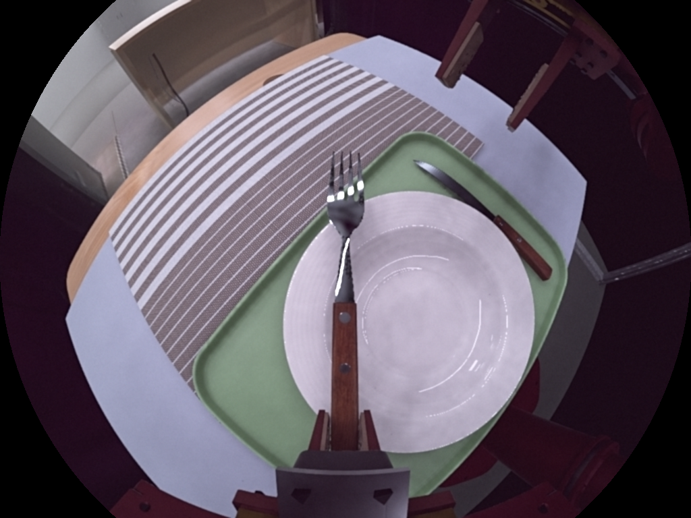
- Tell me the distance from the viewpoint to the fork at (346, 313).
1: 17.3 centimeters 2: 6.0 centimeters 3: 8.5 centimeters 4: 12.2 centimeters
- 4
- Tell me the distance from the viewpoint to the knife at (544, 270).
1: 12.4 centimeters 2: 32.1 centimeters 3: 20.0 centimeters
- 3
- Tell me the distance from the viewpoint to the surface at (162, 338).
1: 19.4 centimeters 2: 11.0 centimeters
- 1
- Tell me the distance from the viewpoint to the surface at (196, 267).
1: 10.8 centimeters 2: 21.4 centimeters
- 2
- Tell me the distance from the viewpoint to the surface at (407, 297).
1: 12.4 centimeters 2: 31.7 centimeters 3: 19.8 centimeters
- 3
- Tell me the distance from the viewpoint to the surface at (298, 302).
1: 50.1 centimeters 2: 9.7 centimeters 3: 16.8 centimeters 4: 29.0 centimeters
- 3
